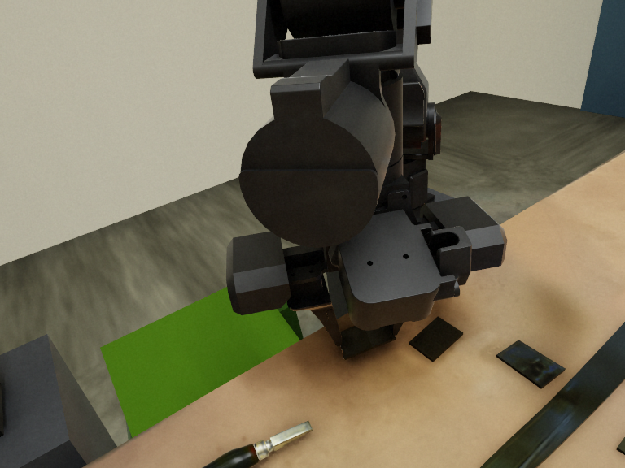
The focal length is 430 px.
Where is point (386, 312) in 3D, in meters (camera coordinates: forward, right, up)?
(0.228, 0.039, -0.041)

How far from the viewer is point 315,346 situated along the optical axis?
1.170 feet

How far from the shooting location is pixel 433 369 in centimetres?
32.3

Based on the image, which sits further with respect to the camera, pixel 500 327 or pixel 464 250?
pixel 500 327

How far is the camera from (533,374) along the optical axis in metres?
0.305

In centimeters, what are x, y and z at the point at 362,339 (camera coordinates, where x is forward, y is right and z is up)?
(34.5, 4.0, -8.4)

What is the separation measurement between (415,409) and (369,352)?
6.0cm

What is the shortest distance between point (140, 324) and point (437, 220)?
151.7 cm

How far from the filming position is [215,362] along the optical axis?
2.708ft

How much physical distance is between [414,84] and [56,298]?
1.858 meters

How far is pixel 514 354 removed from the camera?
12.67 inches

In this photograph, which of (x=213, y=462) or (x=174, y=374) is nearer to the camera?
(x=213, y=462)

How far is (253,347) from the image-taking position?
2.779ft

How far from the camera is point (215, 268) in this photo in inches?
72.41

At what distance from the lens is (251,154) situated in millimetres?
171

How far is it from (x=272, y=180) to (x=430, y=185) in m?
2.167

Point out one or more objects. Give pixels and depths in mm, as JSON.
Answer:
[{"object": "long dark strip", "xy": [552, 418], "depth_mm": 277}, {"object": "black rectangular tile", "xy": [430, 345], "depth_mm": 339}]

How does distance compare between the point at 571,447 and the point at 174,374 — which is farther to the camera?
the point at 174,374
